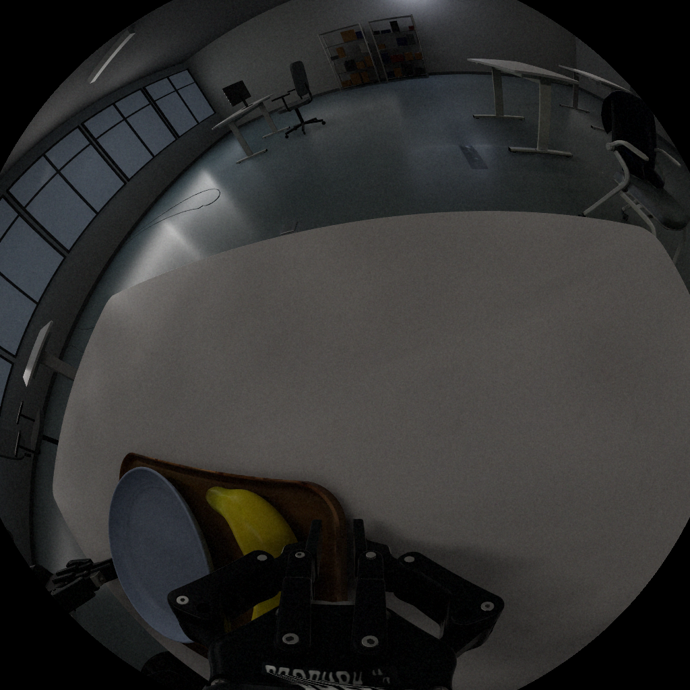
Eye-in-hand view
depth of the surface at <450, 188>
(a) 1410 millimetres (b) 819 millimetres
(a)
What's the depth to the surface at <468, 579>?
(a) 117 millimetres (b) 41 millimetres (c) 69 millimetres
(a)
Depth check: which is nearer the camera, the surface at <396, 269> or the surface at <213, 609>?
(a) the surface at <396, 269> (b) the surface at <213, 609>
(b)
